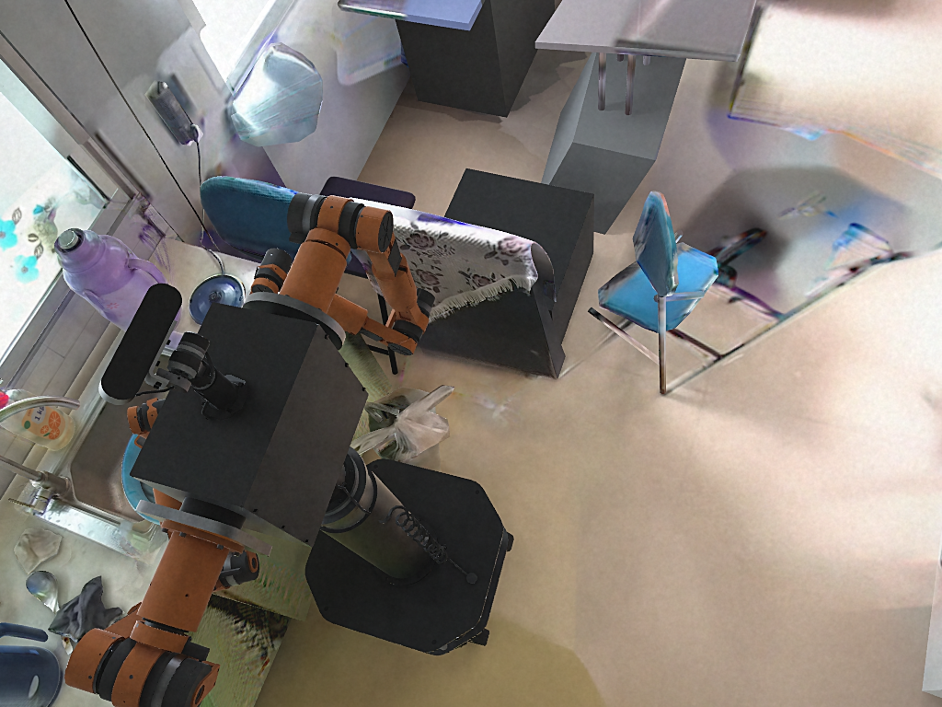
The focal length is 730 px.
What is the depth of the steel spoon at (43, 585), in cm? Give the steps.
Actual size: about 8.9 cm
Edge pixels: (30, 573), (57, 598)
Apparent size = sqrt((57 - 30)^2 + (598 - 573)^2) = 37 px
Depth = focal length * actual size / apparent size = 730 * 8.9 / 37 = 175.6 cm
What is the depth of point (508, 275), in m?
1.923
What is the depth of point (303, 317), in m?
1.116
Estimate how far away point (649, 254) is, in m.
2.049
